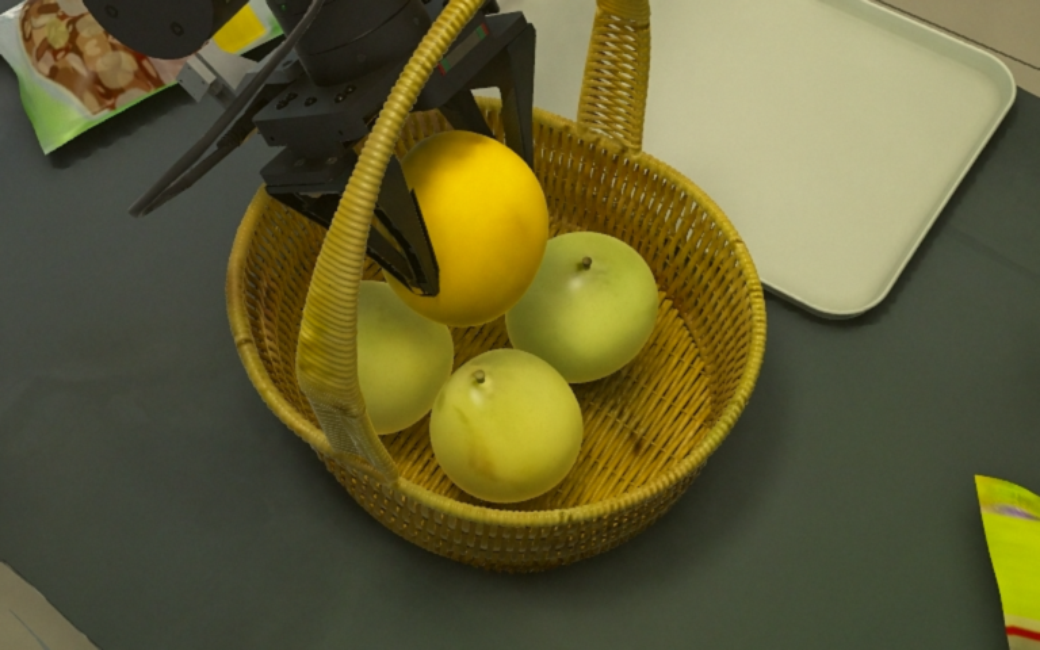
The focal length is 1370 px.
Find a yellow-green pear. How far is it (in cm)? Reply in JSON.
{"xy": [522, 400], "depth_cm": 63.4}
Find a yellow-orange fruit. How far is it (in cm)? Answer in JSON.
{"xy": [485, 243], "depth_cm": 59.2}
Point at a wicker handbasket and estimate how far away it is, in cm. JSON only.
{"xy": [321, 355], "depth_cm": 50.8}
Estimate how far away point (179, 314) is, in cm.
76.0
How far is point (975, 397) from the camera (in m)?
0.715
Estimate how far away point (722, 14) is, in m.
0.859
